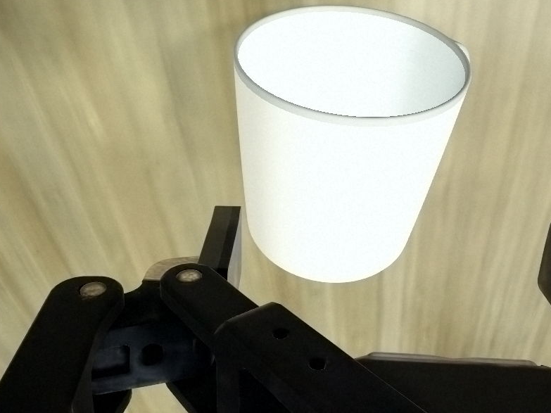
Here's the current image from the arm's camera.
The maximum extent of the white cup is roughly 9.8 cm.
Width-wise, the white cup comes in at 6.5 cm.
The image puts the white cup at a depth of 16.9 cm.
